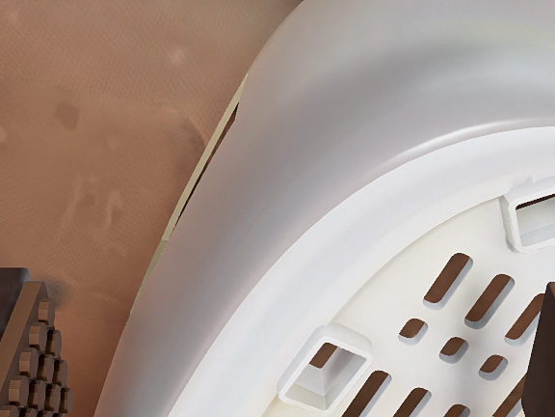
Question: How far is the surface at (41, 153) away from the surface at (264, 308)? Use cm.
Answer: approx. 18.6cm

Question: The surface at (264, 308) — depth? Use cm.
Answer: approx. 14.2cm

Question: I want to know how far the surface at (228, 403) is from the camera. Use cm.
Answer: approx. 15.4cm

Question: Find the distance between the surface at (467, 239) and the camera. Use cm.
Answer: approx. 14.5cm

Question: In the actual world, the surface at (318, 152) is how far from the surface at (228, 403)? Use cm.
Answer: approx. 5.0cm

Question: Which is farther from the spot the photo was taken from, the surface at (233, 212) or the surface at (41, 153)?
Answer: the surface at (41, 153)

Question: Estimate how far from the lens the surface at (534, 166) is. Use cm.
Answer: approx. 13.5cm

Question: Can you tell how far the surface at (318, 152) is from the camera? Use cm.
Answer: approx. 14.0cm

